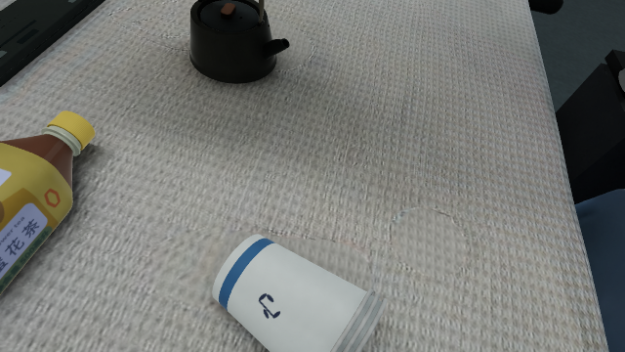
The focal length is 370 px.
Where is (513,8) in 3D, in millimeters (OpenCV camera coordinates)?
(326, -272, 607)

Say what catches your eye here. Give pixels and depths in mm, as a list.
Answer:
- white paper cup (281, 299): 223 mm
- black round kettle lid (229, 14): 386 mm

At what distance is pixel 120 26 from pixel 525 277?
0.500m

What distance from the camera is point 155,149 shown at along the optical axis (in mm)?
348

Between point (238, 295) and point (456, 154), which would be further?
point (456, 154)

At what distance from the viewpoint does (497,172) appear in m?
0.386

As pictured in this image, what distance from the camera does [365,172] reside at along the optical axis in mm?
364

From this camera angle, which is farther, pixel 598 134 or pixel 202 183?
pixel 598 134

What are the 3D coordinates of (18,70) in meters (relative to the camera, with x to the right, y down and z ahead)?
(-0.296, -0.106, 0.376)

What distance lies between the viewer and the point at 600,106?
0.532 metres

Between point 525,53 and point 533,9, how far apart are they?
1027 millimetres

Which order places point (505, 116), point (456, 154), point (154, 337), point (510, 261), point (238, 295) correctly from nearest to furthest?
point (238, 295)
point (154, 337)
point (510, 261)
point (456, 154)
point (505, 116)

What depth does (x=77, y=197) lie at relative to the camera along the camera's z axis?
307mm

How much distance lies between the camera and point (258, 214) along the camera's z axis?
322mm

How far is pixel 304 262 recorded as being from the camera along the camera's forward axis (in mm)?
245

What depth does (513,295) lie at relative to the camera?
30.7 cm

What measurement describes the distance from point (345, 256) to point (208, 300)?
112 millimetres

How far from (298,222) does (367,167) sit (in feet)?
0.308
